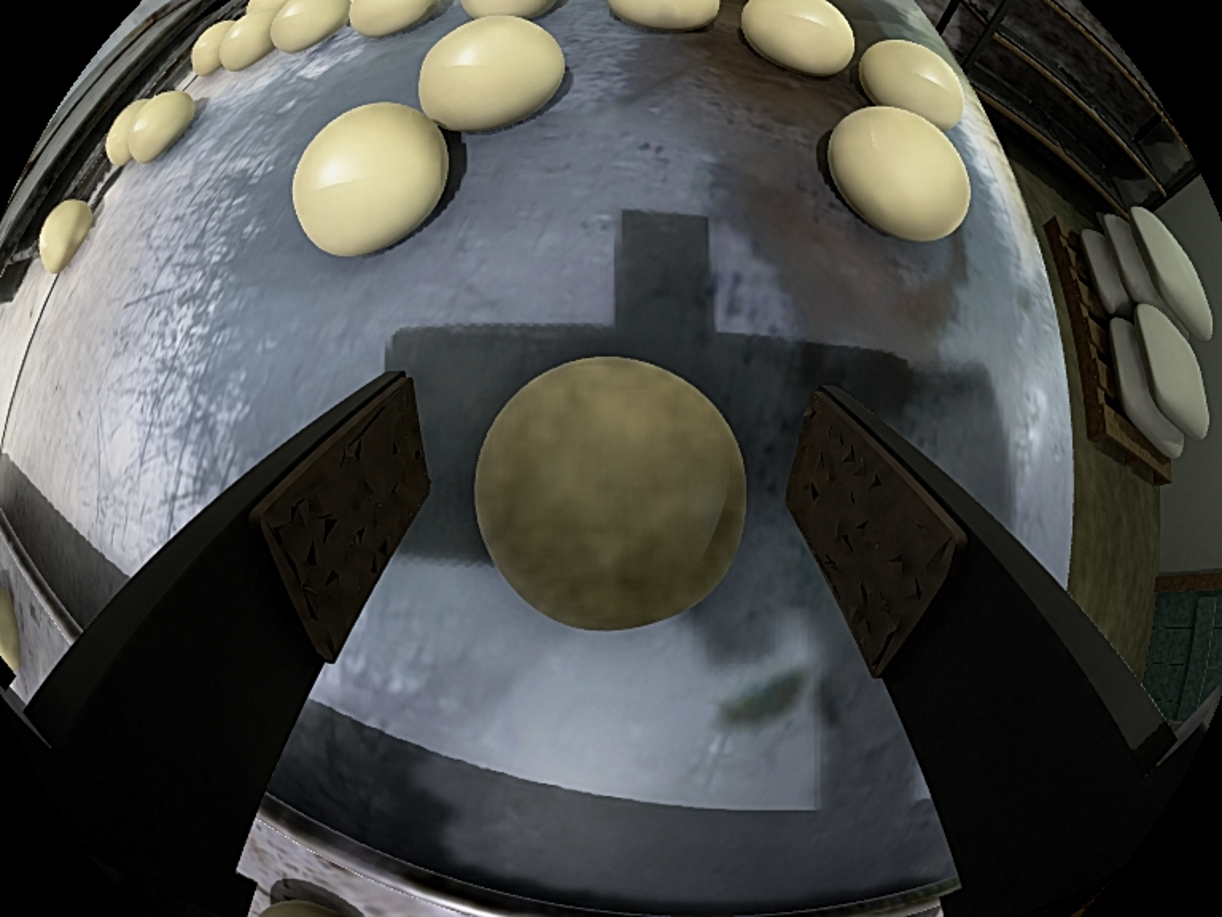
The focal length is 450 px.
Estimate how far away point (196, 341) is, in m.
0.122
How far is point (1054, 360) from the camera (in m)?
0.127
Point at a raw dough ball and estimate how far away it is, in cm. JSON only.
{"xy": [608, 475], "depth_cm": 7.4}
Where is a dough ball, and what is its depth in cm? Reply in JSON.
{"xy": [823, 37], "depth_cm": 12.5}
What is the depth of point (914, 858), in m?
0.089
